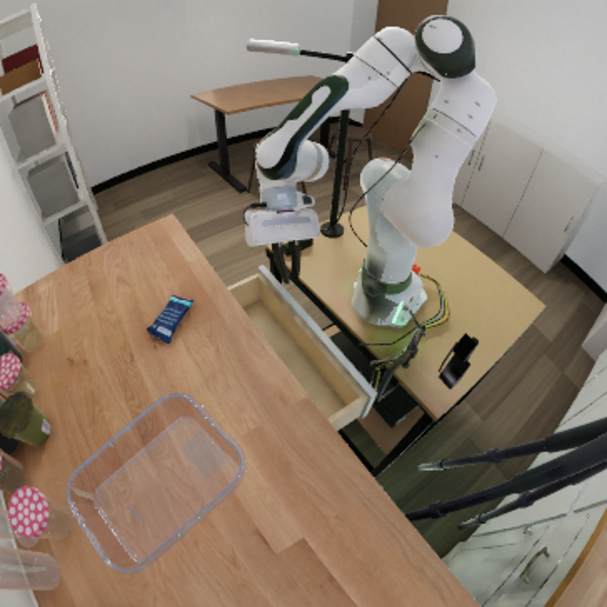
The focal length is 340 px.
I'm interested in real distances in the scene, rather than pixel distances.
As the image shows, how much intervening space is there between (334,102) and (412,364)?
60.9 centimetres

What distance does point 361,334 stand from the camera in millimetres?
856

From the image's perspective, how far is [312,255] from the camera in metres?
1.051

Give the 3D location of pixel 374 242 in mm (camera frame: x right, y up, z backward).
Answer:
(154, 135, -736)

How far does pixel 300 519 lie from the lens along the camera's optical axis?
1.480 ft

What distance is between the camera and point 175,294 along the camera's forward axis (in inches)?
29.37

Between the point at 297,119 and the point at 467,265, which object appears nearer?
the point at 297,119

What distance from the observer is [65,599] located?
0.310m

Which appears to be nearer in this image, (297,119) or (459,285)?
(297,119)

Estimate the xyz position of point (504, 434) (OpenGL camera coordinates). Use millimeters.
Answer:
(1032, -641, -1448)

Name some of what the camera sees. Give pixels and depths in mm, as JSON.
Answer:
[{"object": "clear plastic container", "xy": [194, 476], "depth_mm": 485}, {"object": "stacked jar", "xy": [7, 307], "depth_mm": 528}, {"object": "protein bar", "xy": [179, 304], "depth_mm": 704}]

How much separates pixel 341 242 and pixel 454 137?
59.6 centimetres

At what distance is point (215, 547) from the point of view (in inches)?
16.26

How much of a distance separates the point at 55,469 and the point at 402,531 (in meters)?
0.623

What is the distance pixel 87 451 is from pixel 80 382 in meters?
0.153

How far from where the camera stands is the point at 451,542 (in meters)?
1.114

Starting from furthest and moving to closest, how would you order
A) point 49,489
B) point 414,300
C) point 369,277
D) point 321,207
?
point 321,207 → point 414,300 → point 369,277 → point 49,489

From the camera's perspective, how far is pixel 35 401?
1.798 feet
